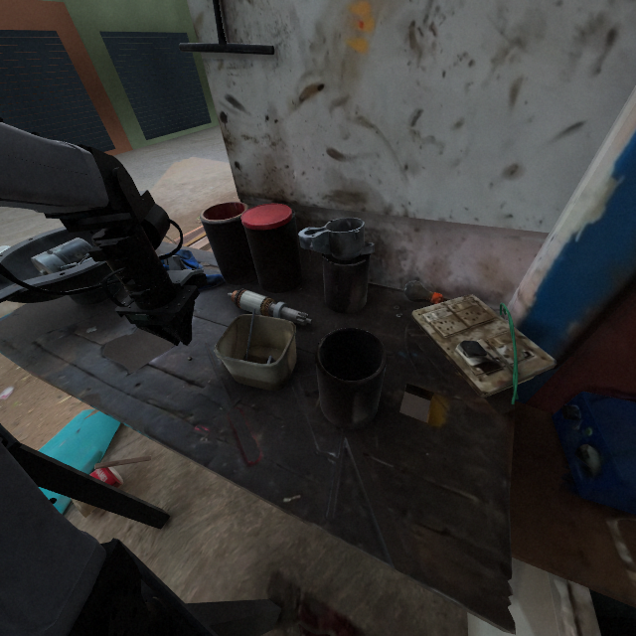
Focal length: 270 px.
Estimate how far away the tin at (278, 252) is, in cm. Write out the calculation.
Real span ≈ 10.6 cm
Endpoints: (253, 259), (298, 247)
Span in the image = √((298 − 253)² + (259 − 247)²) = 47 px
Depth = focal length × real span ÷ span in the image = 270 × 10.6 ÷ 47 = 60.9 cm
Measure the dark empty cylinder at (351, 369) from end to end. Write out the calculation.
Real span ≈ 15.0 cm
Endpoints: (351, 327), (351, 429)
Span in the image = 429 − 327 = 102 px
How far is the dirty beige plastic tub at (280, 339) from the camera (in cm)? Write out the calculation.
Real span ≈ 13.5 cm
Endpoints: (217, 342), (296, 358)
Span in the image = √((296 − 217)² + (358 − 342)²) = 81 px
Depth = focal length × real span ÷ span in the image = 270 × 13.5 ÷ 81 = 45.0 cm
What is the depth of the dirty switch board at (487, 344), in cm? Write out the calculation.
Real span ≈ 18.3 cm
Endpoints: (448, 301), (521, 382)
Span in the image = √((521 − 448)² + (382 − 301)²) = 109 px
Depth = focal length × real span ÷ span in the image = 270 × 18.3 ÷ 109 = 45.3 cm
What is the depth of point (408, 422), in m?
0.408
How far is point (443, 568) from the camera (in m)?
0.292
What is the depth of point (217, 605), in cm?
42.8
